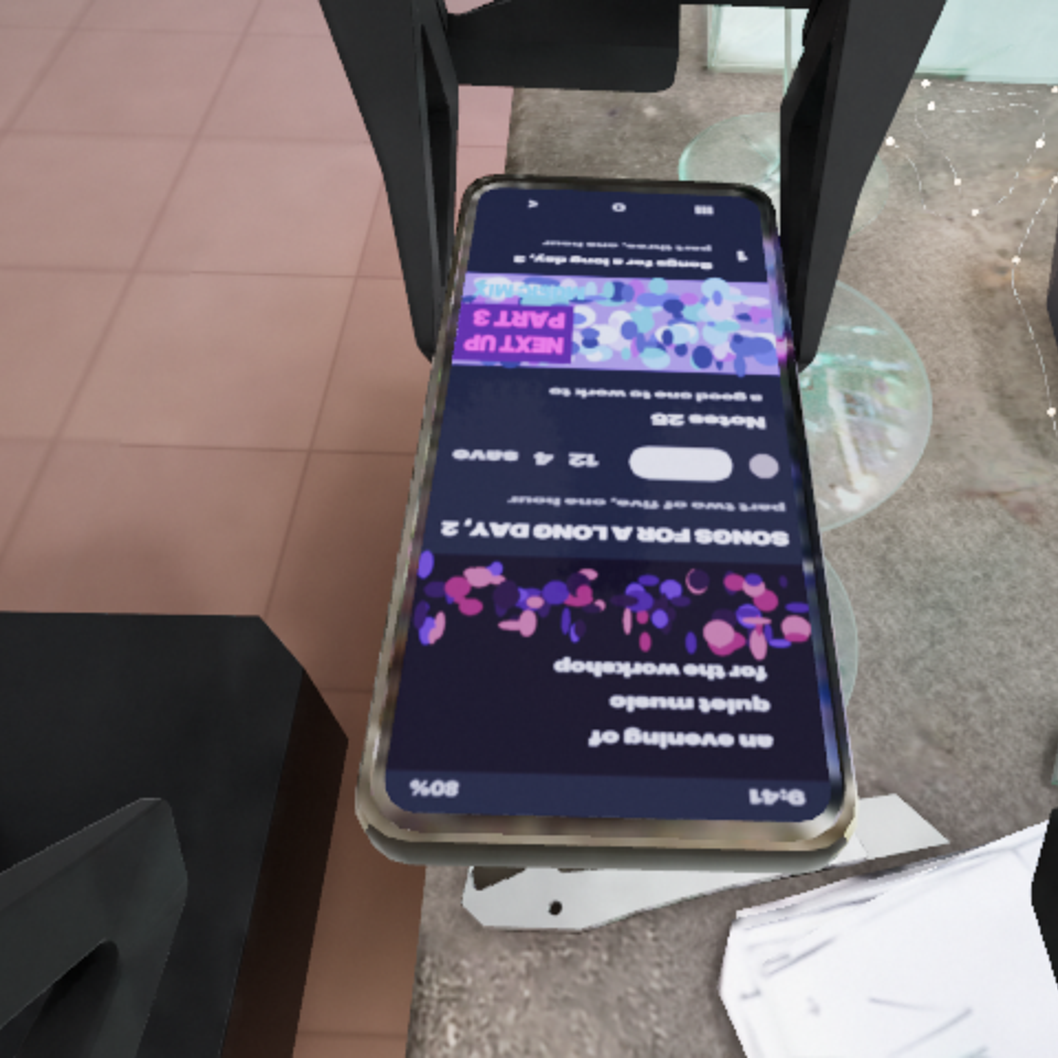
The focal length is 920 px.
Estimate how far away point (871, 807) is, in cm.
35.2
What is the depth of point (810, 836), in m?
0.13
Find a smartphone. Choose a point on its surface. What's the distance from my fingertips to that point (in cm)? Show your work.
Where the fingertips would meet: at (611, 845), depth: about 10.6 cm
Smartphone: at (602, 395), depth: about 17.7 cm
Forward = object depth - fingertip depth = 17.7 - 10.6 = 7.1 cm
Right of the fingertips: about -0.2 cm
Down from the fingertips: about -6.2 cm
Straight-line distance = sqrt(forward^2 + right^2 + down^2) = sqrt(7.1^2 + (-0.2)^2 + (-6.2)^2) = 9.4 cm
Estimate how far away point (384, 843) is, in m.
0.13
